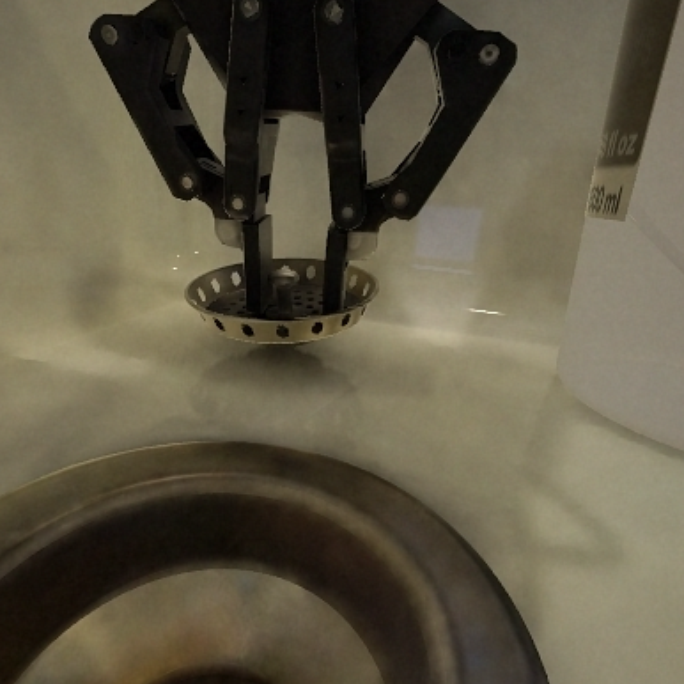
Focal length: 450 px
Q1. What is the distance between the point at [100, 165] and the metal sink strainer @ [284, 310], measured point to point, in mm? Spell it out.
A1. one hundred twenty-two millimetres

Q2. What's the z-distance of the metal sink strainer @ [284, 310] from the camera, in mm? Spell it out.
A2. one hundred ninety-six millimetres

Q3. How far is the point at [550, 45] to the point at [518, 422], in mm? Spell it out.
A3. one hundred ninety millimetres

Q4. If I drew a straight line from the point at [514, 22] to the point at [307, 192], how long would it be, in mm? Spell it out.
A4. one hundred twenty-nine millimetres

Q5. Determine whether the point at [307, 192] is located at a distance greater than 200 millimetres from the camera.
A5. yep

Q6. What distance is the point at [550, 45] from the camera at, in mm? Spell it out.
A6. two hundred thirty millimetres

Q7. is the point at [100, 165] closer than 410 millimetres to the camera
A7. yep

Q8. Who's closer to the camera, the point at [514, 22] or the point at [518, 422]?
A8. the point at [518, 422]

